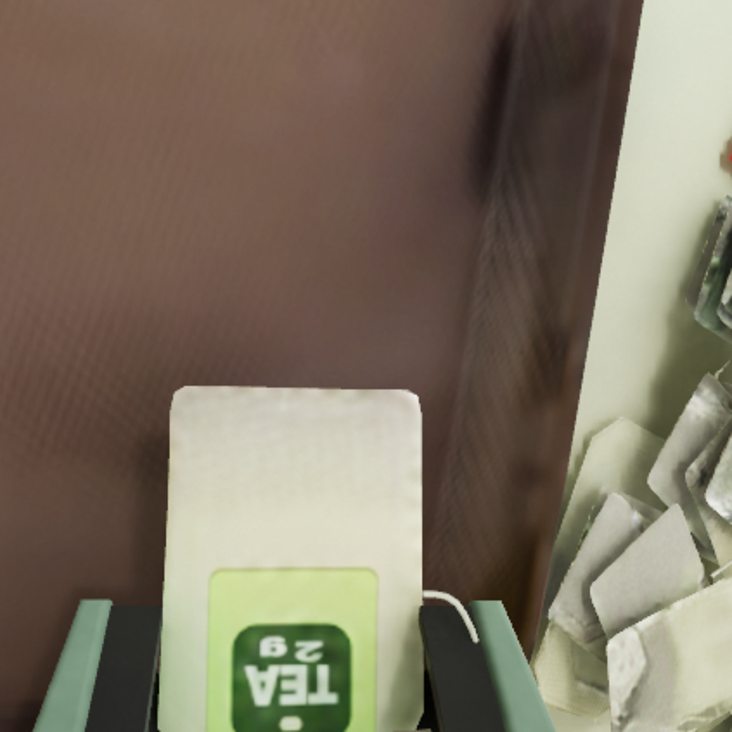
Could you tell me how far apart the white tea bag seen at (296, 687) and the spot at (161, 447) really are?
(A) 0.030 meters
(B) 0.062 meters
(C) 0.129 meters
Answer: B
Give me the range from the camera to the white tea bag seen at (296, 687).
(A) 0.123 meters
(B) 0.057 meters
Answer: A
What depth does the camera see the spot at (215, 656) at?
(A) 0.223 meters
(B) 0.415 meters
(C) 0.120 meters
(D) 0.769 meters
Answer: C
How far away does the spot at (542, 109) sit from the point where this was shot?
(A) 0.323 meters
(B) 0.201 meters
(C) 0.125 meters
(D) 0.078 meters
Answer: B
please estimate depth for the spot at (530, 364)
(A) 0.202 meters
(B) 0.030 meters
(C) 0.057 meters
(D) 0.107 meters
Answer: A
